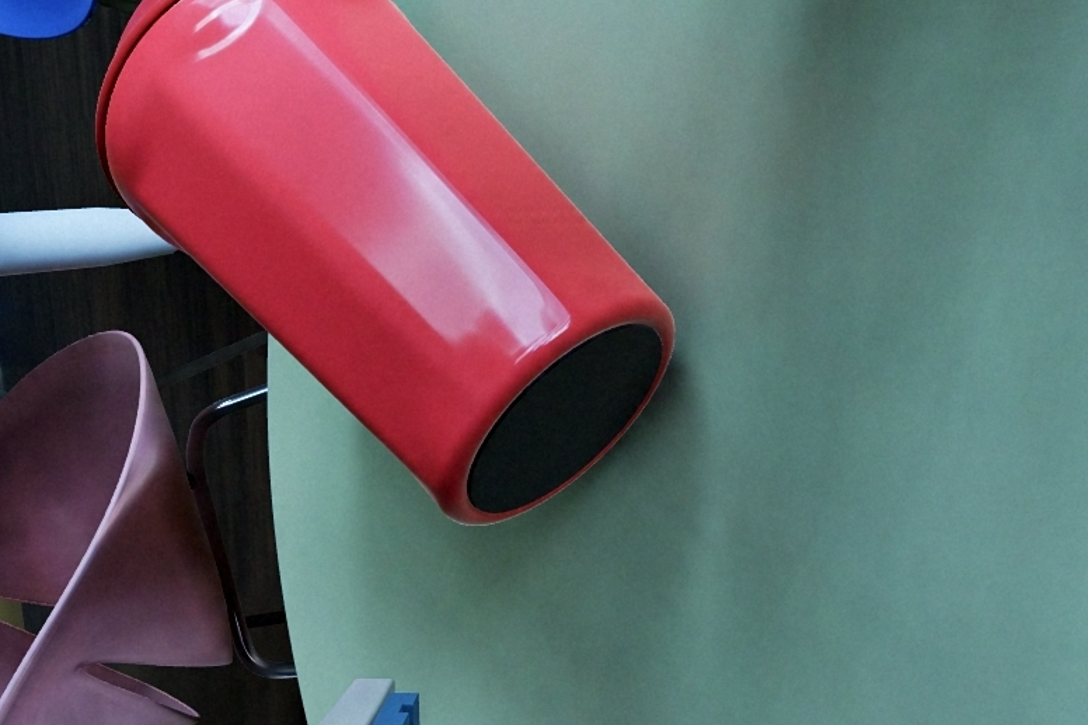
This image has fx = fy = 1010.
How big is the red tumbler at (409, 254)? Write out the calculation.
Actual size ≈ 14.0 cm
Opposite edges: (167, 11), (606, 451)
Size in the image = √((606 − 167)² + (451 − 11)²) = 622 px
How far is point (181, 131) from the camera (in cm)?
22.5
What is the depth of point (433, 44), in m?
0.288
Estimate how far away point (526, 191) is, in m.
0.222
